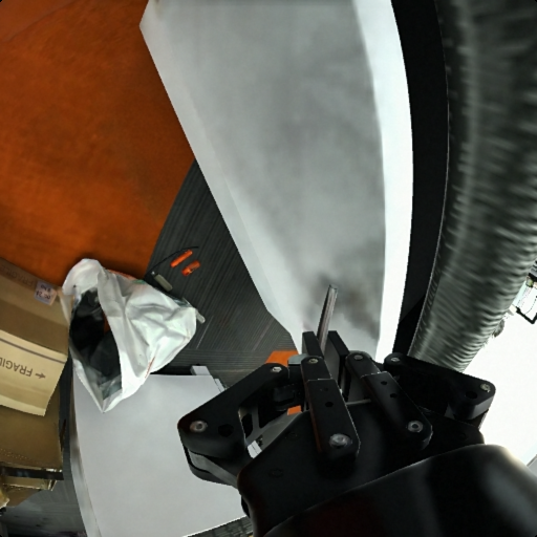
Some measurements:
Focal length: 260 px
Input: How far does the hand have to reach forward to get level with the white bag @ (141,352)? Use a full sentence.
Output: The remaining forward travel before the fingers are even with the white bag @ (141,352) is 25.5 cm.
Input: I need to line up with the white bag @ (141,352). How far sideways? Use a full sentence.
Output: The side offset from the fingertips to the white bag @ (141,352) works out to 27.4 cm left.
